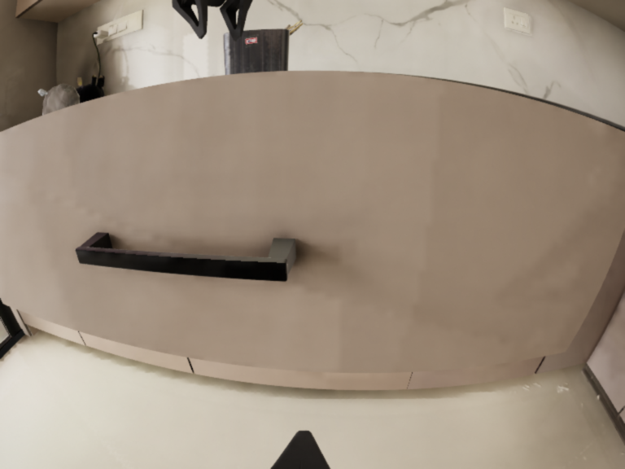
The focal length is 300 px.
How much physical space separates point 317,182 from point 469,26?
1109mm

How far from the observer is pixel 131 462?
0.53 metres

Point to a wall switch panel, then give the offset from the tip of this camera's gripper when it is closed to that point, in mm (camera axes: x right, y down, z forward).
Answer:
[132, 21], offset (-726, -936, 748)

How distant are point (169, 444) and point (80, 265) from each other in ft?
2.40

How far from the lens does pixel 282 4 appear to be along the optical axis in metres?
0.82

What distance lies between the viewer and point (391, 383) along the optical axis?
0.72 meters

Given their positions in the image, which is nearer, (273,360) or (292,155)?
(292,155)

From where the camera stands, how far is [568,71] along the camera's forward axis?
0.77 m

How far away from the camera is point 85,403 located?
66.7cm

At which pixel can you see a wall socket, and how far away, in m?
(517, 19), 0.727 m

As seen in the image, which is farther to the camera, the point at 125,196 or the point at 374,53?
the point at 374,53

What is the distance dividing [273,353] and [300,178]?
0.392 feet

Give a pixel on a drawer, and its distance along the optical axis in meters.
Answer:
(339, 203), 0.145 meters

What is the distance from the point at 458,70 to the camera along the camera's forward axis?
856 mm

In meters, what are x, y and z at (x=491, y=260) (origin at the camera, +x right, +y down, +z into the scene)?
(0.103, 0.015, 0.150)

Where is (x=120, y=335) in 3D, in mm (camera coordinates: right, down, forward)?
(-158, 84, 202)

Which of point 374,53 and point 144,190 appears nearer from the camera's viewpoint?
point 144,190

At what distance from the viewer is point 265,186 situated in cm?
14.5

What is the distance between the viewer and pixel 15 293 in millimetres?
208

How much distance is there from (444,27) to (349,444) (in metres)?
1.33
